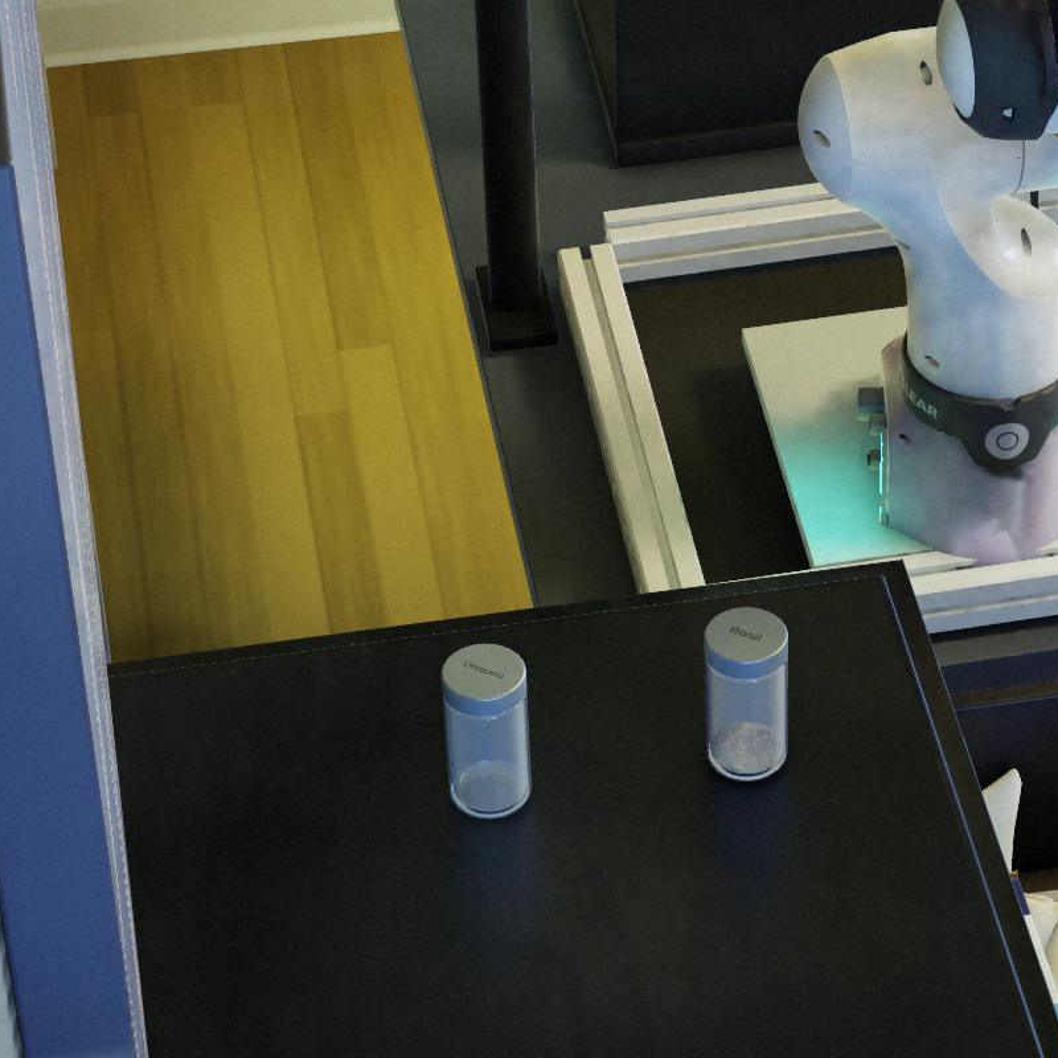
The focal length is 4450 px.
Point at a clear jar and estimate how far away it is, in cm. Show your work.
Position in the image: (480, 778)
Endpoints: (447, 759), (530, 754)
Size in the image = sqrt((530 - 447)**2 + (759 - 754)**2) = 83 px
Actual size ~ 4.4 cm
Depth = focal length * actual size / size in the image = 4450 * 4.4 / 83 = 235.9 cm
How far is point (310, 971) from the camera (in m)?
2.304
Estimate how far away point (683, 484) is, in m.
3.099
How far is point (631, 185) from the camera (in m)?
3.368
